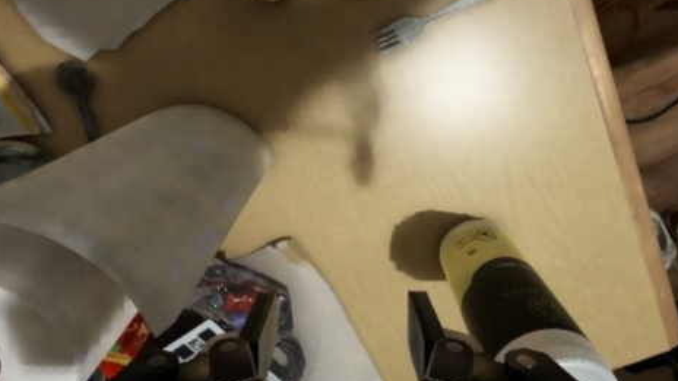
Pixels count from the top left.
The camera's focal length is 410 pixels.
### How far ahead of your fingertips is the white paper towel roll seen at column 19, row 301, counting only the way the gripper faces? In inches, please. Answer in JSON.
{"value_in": 0.8}

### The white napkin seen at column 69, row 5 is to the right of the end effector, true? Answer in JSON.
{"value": false}

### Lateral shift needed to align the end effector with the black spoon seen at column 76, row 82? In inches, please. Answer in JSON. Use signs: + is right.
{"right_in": -11.2}

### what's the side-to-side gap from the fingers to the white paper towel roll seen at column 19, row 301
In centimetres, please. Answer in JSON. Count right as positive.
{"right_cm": -15.0}

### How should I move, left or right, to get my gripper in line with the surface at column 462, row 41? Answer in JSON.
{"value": "right"}

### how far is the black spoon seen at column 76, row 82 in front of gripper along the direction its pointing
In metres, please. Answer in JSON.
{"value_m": 0.283}

